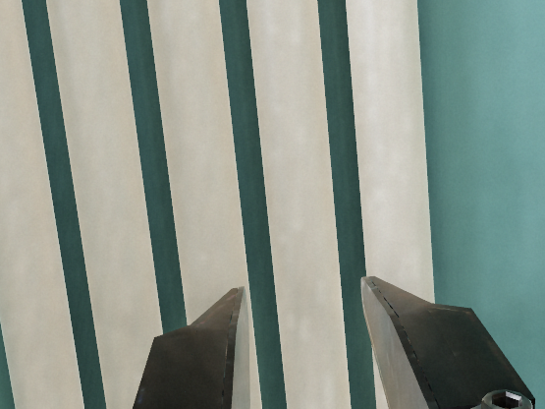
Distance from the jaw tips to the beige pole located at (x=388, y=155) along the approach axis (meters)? 0.023 m
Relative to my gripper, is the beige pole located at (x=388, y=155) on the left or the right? right
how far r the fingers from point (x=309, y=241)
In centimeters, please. 2.0 cm
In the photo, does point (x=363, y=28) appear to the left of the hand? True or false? false
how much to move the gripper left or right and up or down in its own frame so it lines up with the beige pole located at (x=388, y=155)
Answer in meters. 0.020 m right; 0.023 m up
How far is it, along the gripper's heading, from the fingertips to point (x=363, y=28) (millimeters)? 30 mm
